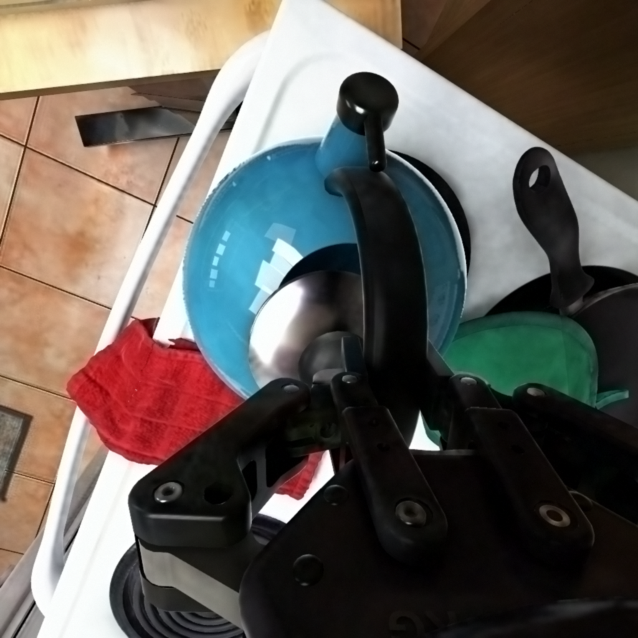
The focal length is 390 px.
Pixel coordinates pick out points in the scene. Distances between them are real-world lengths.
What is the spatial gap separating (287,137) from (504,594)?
314 millimetres

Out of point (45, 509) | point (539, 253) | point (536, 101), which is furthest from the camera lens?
point (45, 509)

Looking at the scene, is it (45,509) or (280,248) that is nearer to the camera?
(280,248)

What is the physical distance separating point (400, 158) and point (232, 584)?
0.232 meters

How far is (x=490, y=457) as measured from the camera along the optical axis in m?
0.084

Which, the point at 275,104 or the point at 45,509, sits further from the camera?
the point at 45,509

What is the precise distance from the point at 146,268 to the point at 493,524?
1.297 ft

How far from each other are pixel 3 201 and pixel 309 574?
1.434 m

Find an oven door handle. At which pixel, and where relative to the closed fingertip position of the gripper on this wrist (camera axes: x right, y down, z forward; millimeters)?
(235,75), offset (-101, -230, 170)

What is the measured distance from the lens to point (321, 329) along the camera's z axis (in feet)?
0.681

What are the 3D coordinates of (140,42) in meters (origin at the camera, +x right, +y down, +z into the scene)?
(-0.195, -0.302, 0.424)

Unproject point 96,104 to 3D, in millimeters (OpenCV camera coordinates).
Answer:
(-608, -586, 1061)

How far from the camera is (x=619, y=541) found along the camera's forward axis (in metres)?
0.071

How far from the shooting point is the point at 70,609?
0.431 m

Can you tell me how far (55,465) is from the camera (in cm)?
138.9

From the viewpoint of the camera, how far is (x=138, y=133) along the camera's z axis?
973 millimetres

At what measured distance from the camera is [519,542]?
0.070 metres

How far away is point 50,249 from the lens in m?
1.164
